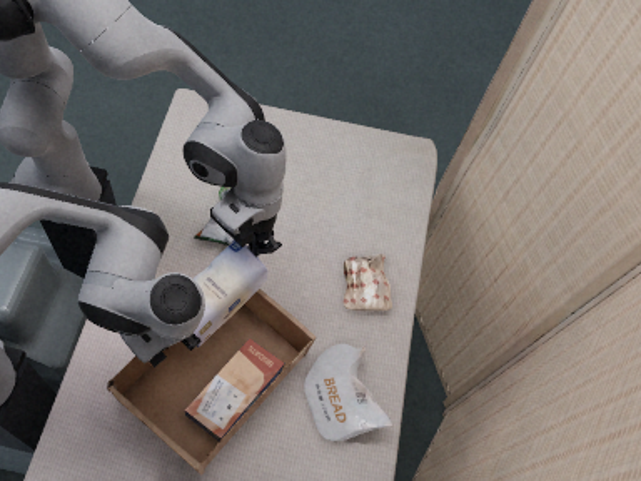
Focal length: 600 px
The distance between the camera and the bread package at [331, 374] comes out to 132 centimetres.
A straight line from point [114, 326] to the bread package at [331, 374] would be 61 centimetres long.
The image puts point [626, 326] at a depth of 101 centimetres.
